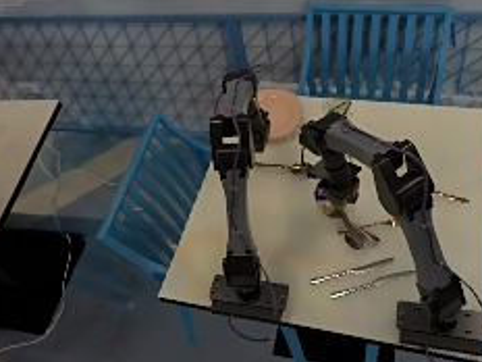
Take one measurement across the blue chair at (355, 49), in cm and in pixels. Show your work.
True span ≈ 50.6 cm
Edges: (305, 46), (446, 56)
Span in pixels = √((446 − 305)² + (56 − 46)²) = 141 px
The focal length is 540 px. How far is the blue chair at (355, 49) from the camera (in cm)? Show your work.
Distance from the camera = focal length × true span ÷ span in pixels = 540 × 50.6 ÷ 141 = 193.8 cm
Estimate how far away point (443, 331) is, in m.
1.217
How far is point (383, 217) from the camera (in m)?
1.467
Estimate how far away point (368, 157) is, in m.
1.081
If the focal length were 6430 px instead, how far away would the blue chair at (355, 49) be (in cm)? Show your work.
Distance from the camera = focal length × true span ÷ span in pixels = 6430 × 50.6 ÷ 141 = 2307.5 cm
